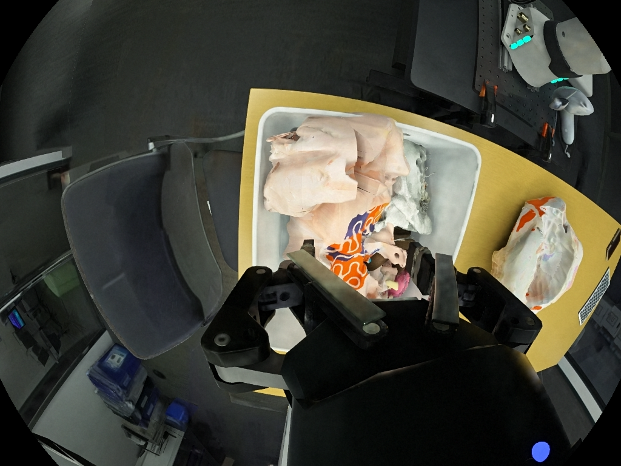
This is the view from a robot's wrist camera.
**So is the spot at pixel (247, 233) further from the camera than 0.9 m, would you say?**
No.

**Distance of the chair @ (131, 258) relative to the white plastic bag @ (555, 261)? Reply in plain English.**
approx 1.074 m

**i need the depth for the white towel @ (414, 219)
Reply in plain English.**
Roughly 0.355 m from the viewpoint.

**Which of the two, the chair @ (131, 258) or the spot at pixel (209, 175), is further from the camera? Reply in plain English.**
That would be the spot at pixel (209, 175).

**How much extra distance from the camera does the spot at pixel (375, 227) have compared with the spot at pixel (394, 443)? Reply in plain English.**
0.348 m more distance.

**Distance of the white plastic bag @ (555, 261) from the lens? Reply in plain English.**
It's roughly 0.389 m from the lens.

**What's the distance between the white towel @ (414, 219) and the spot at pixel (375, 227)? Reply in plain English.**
Around 0.067 m, point to point.

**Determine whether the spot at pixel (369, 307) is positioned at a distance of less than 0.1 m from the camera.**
Yes.

